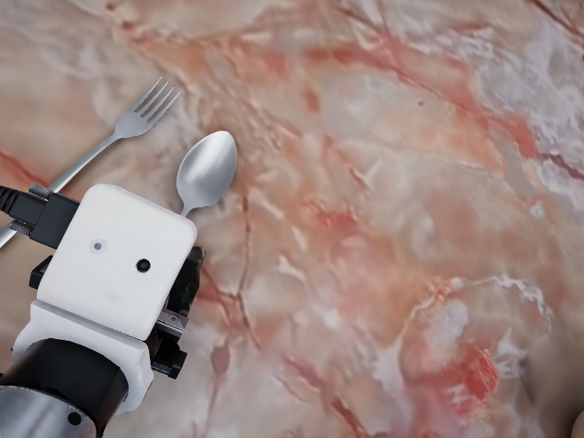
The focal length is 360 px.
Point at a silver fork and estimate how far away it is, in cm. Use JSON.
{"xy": [125, 128], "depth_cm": 29.6}
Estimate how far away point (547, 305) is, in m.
0.378
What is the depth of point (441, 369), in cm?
32.6
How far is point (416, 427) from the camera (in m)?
0.307
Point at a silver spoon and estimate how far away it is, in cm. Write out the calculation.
Location: (211, 164)
Opposite edges: (181, 162), (229, 186)
Apparent size = sqrt((229 - 181)^2 + (186 - 162)^2) = 54 px
Real size ≈ 4.3 cm
Distance from the camera = focal length * real size / apparent size = 360 * 4.3 / 54 = 28.7 cm
